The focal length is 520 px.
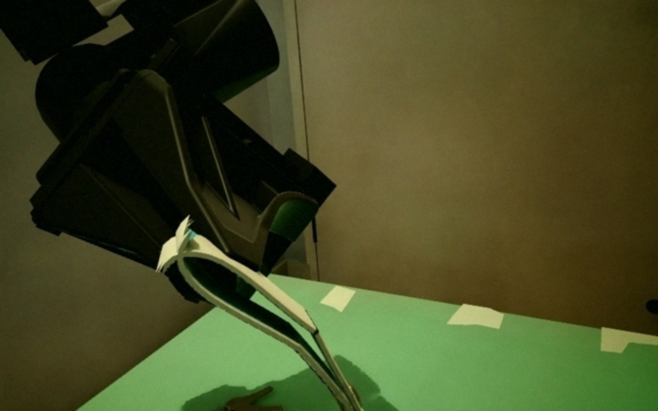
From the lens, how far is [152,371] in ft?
1.57

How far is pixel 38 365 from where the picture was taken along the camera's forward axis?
3.200 feet

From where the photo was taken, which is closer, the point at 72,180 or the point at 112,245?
the point at 112,245

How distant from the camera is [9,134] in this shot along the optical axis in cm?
88.9

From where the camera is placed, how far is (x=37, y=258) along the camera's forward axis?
3.129 feet

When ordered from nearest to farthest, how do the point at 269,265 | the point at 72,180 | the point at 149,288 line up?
the point at 72,180
the point at 269,265
the point at 149,288

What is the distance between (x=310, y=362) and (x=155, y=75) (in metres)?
0.10

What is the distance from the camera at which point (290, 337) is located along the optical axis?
12.7 centimetres

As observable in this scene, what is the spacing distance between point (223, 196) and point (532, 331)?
42.8 centimetres

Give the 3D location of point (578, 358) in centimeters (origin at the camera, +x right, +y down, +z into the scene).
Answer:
(21.9, 13.4, 45.7)

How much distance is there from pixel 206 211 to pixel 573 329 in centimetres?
47.1

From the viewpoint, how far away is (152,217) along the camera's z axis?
155 mm

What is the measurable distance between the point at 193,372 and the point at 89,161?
0.35m

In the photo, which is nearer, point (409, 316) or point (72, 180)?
point (72, 180)

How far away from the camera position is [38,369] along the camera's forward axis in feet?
3.20

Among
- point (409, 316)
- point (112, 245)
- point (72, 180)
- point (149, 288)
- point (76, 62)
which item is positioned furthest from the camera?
point (149, 288)

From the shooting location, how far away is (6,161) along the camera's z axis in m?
0.89

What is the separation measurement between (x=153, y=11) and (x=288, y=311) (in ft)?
0.62

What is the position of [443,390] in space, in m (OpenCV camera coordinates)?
(0.094, 0.152, 0.428)

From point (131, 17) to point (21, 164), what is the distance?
771mm

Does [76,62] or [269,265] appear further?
[269,265]

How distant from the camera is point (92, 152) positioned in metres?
0.17

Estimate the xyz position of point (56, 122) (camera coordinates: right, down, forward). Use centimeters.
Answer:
(-12.9, -3.9, 24.6)
